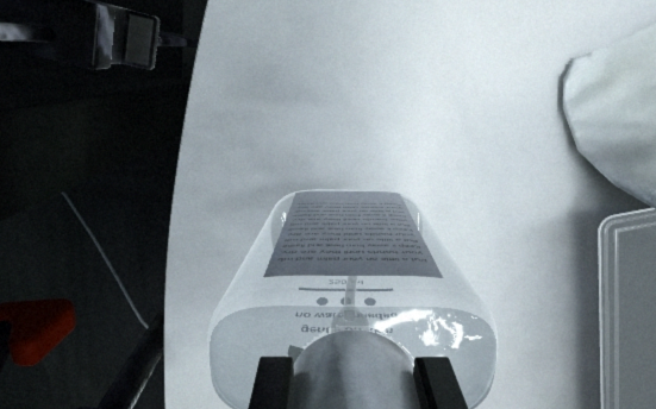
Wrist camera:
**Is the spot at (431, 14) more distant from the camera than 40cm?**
no

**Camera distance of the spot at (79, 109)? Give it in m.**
It's 0.411m away.

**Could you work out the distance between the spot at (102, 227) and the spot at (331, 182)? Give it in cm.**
The distance is about 96.7cm.

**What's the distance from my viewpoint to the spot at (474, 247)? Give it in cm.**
That's 27.2cm.

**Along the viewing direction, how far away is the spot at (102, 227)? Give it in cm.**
I'd say 106.2cm.

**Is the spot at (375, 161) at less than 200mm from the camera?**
no

